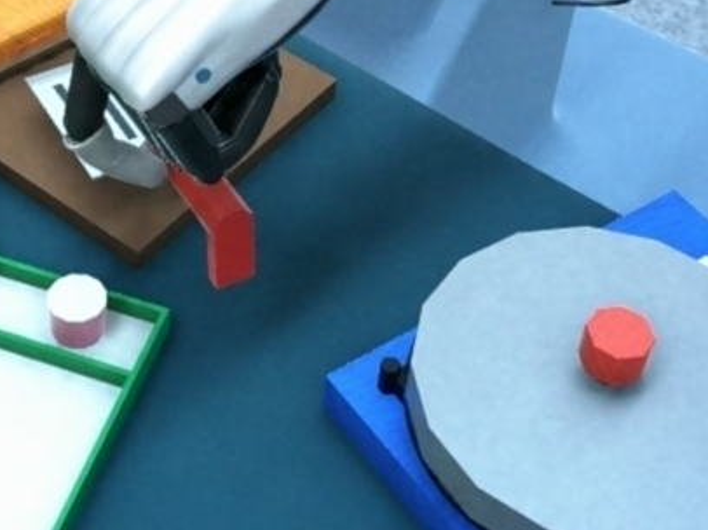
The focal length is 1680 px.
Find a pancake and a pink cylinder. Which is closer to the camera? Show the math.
Pancake: pixel (4, 32), depth ≈ 85.3 cm
Pink cylinder: pixel (77, 330), depth ≈ 74.1 cm
Comparison: 74.1 < 85.3
Closer: pink cylinder
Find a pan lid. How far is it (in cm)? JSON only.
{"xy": [600, 408], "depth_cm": 67.1}
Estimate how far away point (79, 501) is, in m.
0.69
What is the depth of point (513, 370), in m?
0.68
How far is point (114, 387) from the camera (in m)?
0.74
